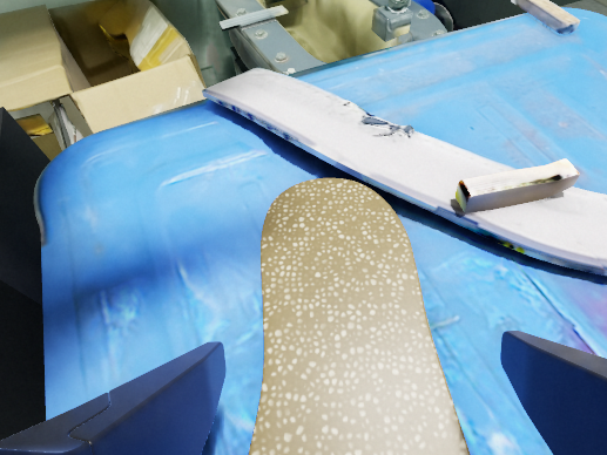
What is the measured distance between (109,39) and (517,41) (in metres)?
0.856

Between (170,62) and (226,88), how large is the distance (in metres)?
0.461

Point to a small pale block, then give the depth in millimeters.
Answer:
[541,188], 163 millimeters

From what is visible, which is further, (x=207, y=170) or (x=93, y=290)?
(x=207, y=170)

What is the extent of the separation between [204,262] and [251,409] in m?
0.072

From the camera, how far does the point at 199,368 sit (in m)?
0.087

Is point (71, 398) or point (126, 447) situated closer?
point (126, 447)

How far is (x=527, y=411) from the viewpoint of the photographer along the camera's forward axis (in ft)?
0.282

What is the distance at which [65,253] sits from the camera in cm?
18.9

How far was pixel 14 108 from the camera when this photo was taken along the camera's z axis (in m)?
0.567

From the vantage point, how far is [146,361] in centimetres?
15.3

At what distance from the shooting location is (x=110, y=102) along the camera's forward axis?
59.9 centimetres

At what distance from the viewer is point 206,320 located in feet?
0.529

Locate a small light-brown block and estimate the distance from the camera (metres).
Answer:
(545, 8), 0.272 metres

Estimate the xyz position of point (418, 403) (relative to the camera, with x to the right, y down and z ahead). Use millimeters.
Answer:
(39, 59, 117)

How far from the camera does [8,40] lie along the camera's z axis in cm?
69.6

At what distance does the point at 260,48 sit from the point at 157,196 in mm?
367

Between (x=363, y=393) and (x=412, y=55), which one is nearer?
(x=363, y=393)

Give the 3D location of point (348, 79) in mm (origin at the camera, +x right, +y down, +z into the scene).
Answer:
(32, -97, 251)
